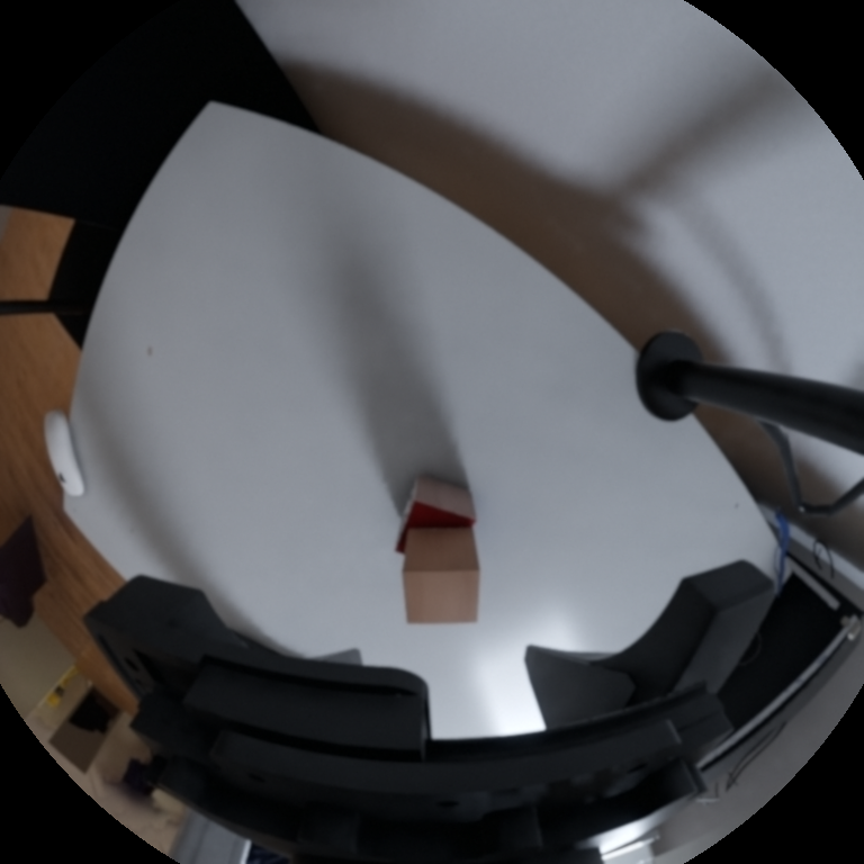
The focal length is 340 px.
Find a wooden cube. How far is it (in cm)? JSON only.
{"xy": [432, 576], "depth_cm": 15.9}
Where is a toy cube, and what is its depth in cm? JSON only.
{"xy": [441, 497], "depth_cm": 21.2}
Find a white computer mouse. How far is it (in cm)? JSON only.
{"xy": [70, 470], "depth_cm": 23.6}
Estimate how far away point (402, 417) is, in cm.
22.9
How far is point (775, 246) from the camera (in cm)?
12.3
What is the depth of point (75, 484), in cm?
24.4
